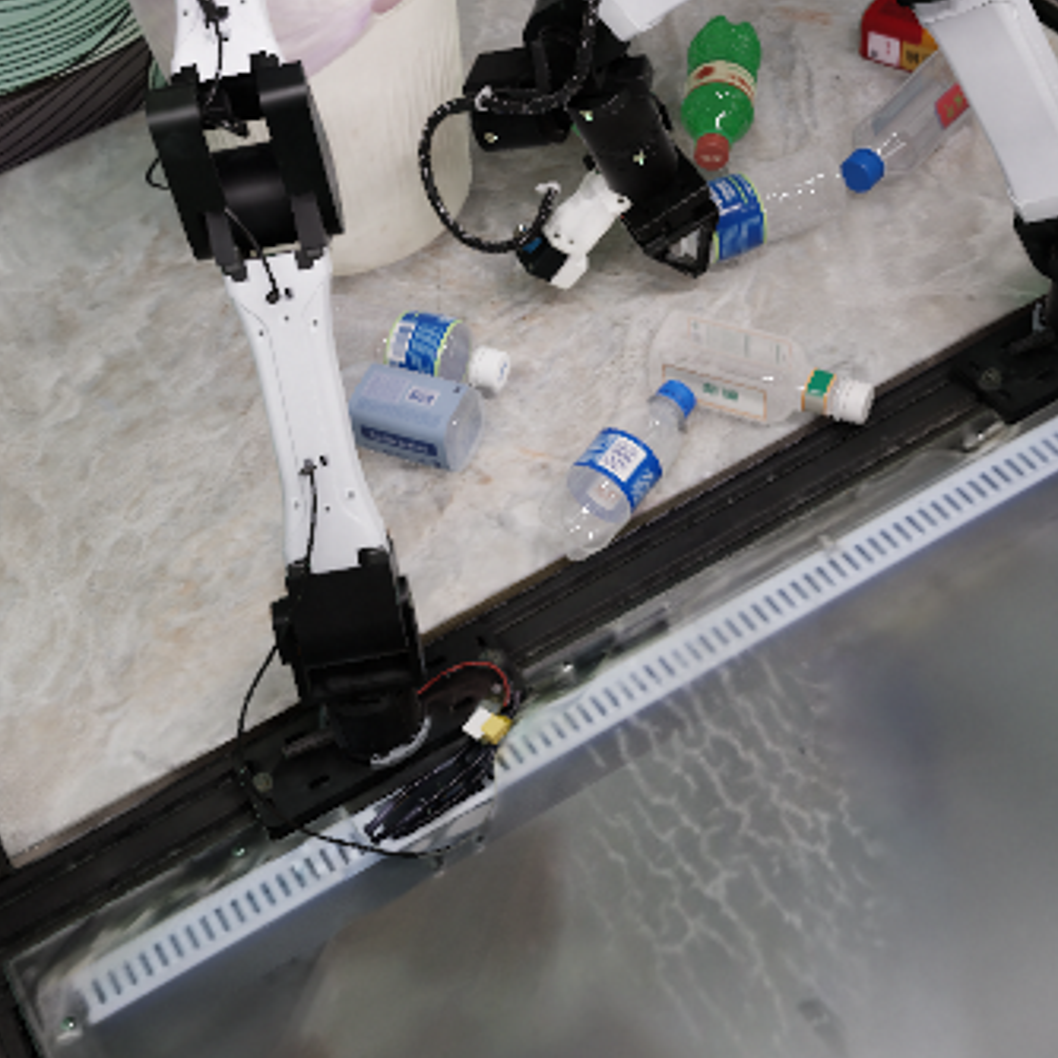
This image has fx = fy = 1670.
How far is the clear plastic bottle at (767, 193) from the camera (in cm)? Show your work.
True size ≈ 5.9 cm
Opposite edges: (759, 168), (783, 237)
Apparent size = √((783 − 759)² + (237 − 168)²) = 73 px
Depth = focal length × true size / apparent size = 1670 × 5.9 / 73 = 135.0 cm
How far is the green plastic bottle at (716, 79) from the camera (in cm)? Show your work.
True size ≈ 5.8 cm
Opposite edges: (688, 76), (756, 84)
Apparent size = √((756 − 688)² + (84 − 76)²) = 68 px
Depth = focal length × true size / apparent size = 1670 × 5.8 / 68 = 142.4 cm
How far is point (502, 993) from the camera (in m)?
1.02
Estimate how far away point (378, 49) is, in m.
1.25
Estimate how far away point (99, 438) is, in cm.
135.7
